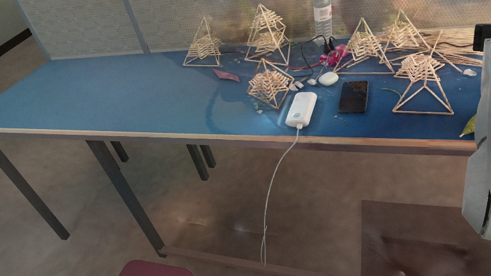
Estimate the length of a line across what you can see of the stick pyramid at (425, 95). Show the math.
Real span ≈ 13.7 cm
Edge pixels: (409, 85), (452, 114)
Span in pixels = √((452 − 409)² + (114 − 85)²) = 52 px
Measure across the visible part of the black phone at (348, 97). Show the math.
Real span ≈ 8.3 cm
Edge pixels: (339, 97), (367, 97)
Span in pixels = 367 − 339 = 28 px
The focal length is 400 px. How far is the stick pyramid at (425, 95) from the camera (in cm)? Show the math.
Distance = focal length × real span / span in pixels = 400 × 13.7 / 52 = 105.4 cm
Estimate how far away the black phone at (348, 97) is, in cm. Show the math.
Distance = focal length × real span / span in pixels = 400 × 8.3 / 28 = 118.6 cm
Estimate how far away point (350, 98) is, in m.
1.214
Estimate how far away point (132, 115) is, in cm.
147.5
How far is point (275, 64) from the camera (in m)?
1.516
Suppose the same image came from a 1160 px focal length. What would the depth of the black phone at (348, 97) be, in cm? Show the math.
Distance = focal length × real span / span in pixels = 1160 × 8.3 / 28 = 343.9 cm
